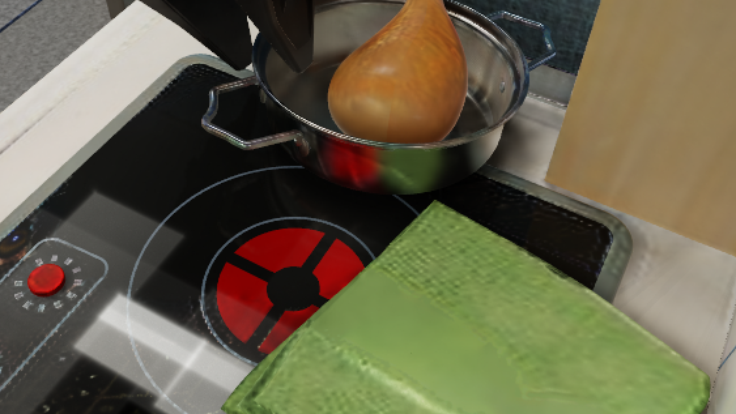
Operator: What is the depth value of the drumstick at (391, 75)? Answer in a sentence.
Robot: Seen from the camera, the drumstick at (391, 75) lies at a depth of 27.2 centimetres.
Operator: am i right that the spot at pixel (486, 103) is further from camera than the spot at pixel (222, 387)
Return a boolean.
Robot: true
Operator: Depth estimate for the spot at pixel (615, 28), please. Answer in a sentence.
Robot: The distance from the camera to the spot at pixel (615, 28) is 23.9 centimetres.
